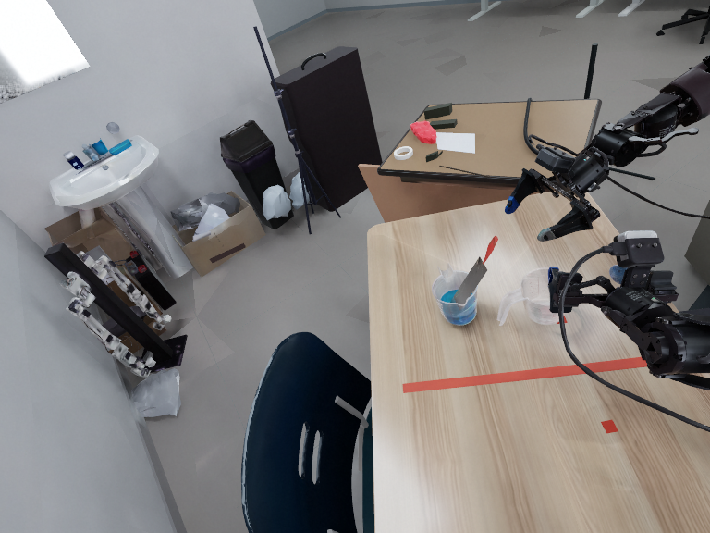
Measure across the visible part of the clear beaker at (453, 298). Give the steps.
Physical size ≈ 11.6 cm
Endpoints: (453, 324), (455, 270)
Size in the image = √((455 - 453)² + (324 - 270)²) = 54 px
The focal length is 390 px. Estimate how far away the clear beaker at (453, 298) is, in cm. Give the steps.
Distance from the camera = focal length × physical size / size in the image = 390 × 11.6 / 54 = 83.8 cm
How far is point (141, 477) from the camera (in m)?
1.383
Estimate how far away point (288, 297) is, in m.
2.110
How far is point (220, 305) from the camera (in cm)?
219.8
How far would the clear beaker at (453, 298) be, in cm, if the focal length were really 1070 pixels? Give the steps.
Distance from the camera = focal length × physical size / size in the image = 1070 × 11.6 / 54 = 229.9 cm
